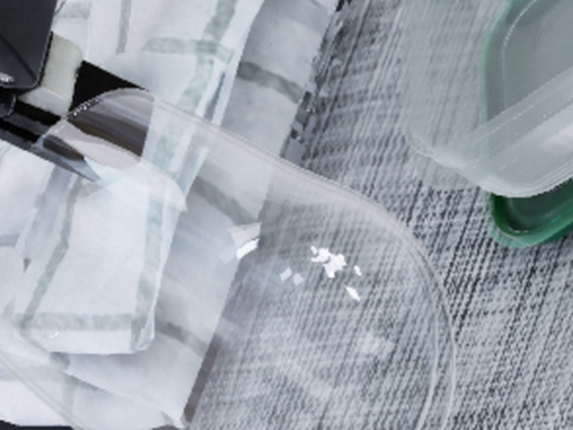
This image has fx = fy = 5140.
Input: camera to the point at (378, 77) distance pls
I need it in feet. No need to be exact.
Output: 4
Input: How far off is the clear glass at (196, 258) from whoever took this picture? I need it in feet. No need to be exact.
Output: 4
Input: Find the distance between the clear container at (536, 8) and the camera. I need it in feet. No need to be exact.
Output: 4
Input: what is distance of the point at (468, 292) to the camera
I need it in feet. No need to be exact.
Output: 4
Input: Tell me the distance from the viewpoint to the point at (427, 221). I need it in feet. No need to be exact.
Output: 4
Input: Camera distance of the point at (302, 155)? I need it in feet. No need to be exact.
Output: 4
